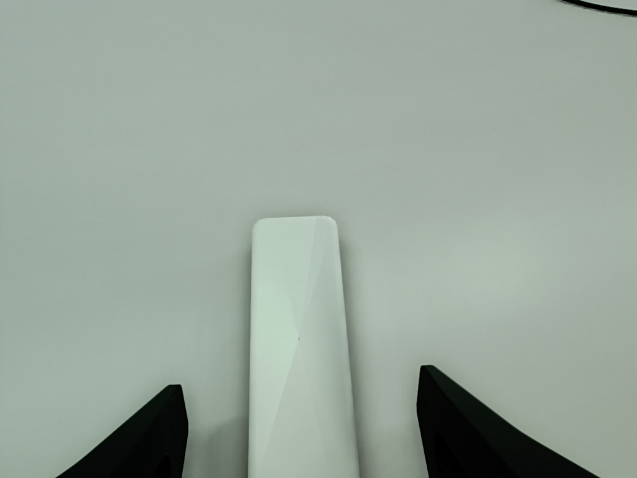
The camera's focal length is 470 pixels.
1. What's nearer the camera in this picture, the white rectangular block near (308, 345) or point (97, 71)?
the white rectangular block near (308, 345)
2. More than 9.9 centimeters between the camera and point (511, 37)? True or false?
true
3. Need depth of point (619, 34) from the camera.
19.9 centimeters
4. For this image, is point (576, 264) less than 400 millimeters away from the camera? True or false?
true
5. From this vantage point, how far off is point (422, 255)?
14.4 centimeters
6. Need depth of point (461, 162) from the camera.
16.3 centimeters
